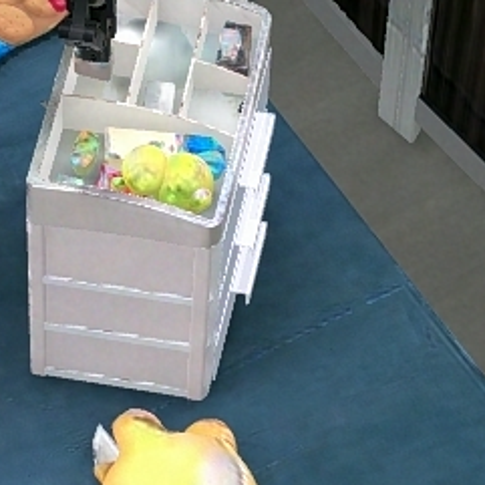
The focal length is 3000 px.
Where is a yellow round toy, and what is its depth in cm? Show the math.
Pixel: (190, 190)
Edges: (125, 161), (212, 190)
Size in the image = √((212 - 125)² + (190 - 161)²) = 92 px
Real size ≈ 6.6 cm
Depth = focal length · real size / size in the image = 3000 · 6.6 / 92 = 215.2 cm
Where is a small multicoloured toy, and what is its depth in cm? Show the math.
Pixel: (83, 143)
Edges: (78, 174), (89, 130)
Size in the image = √((89 - 78)² + (174 - 130)²) = 45 px
Real size ≈ 3.3 cm
Depth = focal length · real size / size in the image = 3000 · 3.3 / 45 = 220.0 cm
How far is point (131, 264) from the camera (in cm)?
218.2
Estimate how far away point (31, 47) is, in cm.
250.4
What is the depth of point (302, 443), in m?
2.292
